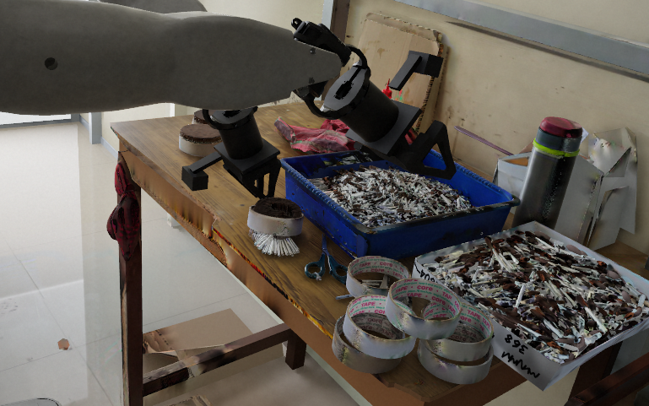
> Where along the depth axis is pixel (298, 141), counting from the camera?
123.2 cm
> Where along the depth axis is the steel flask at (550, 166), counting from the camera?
97.9 cm
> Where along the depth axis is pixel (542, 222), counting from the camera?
101.8 cm
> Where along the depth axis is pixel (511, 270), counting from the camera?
87.0 cm
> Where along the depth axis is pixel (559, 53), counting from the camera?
112.1 cm
